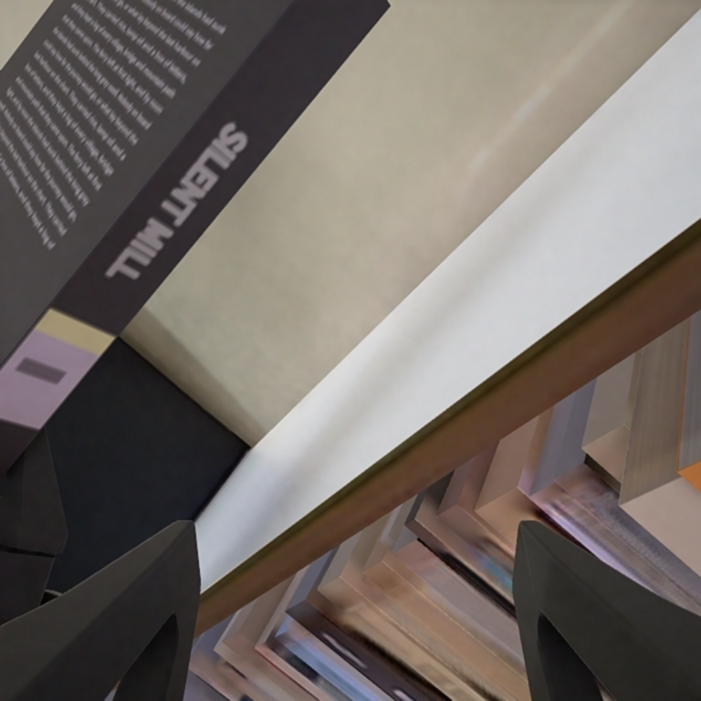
Give me the range from the camera to the shelf book near 322,627.
0.443 meters

What's the camera's distance to the spot at 547,562?
0.094 meters

Does the camera see the spot at 70,197 from a shorter distance than the spot at 441,511?
yes

Is the spot at 632,509 further away from the camera than the spot at 628,517?
no

Depth estimate for the spot at 30,650, please.
0.064 meters

